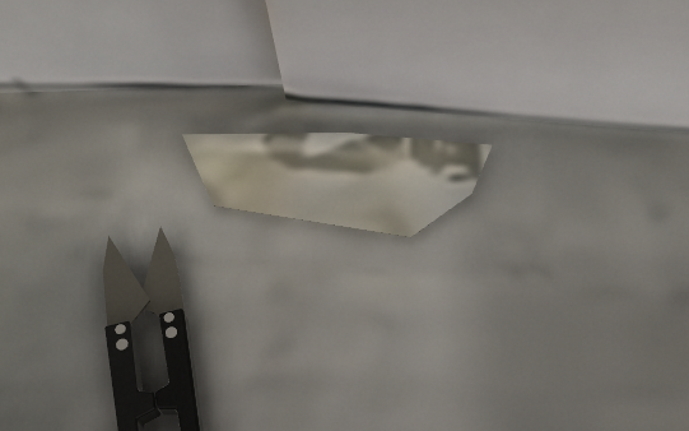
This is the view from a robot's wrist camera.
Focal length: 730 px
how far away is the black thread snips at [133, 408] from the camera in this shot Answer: about 211 mm
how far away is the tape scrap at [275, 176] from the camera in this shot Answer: about 264 mm
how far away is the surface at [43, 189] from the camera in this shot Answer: about 266 mm
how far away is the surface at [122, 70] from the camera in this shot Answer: about 278 mm
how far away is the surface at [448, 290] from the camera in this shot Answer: about 241 mm
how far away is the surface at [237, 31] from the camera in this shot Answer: about 258 mm
